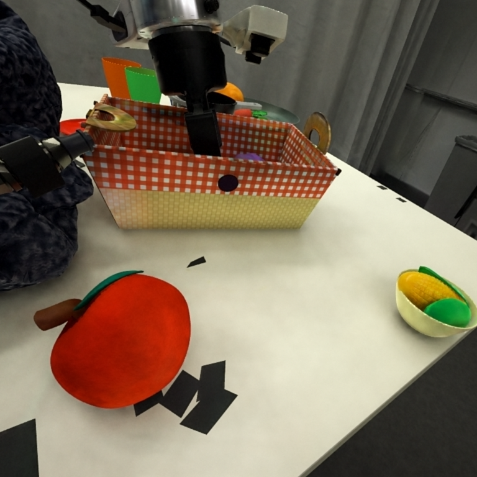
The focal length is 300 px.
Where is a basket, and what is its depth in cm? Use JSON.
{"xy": [143, 161], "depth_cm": 27.8}
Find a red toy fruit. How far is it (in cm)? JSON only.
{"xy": [107, 346], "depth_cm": 15.4}
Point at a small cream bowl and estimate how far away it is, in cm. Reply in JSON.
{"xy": [431, 327], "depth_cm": 27.7}
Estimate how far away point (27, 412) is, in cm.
17.6
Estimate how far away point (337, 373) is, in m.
0.24
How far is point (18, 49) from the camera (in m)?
0.26
